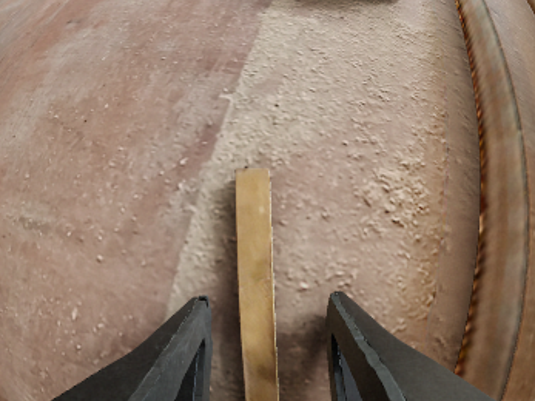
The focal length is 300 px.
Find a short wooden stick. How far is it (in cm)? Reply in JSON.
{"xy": [259, 269], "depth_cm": 9.7}
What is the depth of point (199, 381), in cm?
8.0
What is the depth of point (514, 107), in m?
0.09
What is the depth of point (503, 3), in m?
0.10
